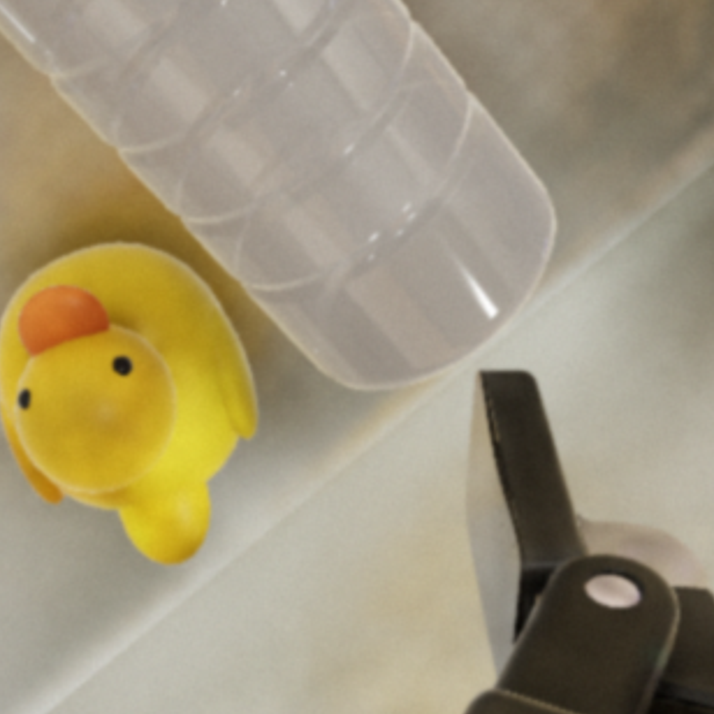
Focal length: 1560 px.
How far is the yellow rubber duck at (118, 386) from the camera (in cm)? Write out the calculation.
Physical span ≈ 6.7 cm
Endpoints: (0, 327), (236, 445)
Span in pixels = √((236 − 0)² + (445 − 327)²) = 264 px
Depth = focal length × physical span ÷ span in pixels = 1560 × 6.7 ÷ 264 = 39.6 cm
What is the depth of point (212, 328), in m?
0.386
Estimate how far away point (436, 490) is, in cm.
39.5
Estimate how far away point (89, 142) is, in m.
0.388
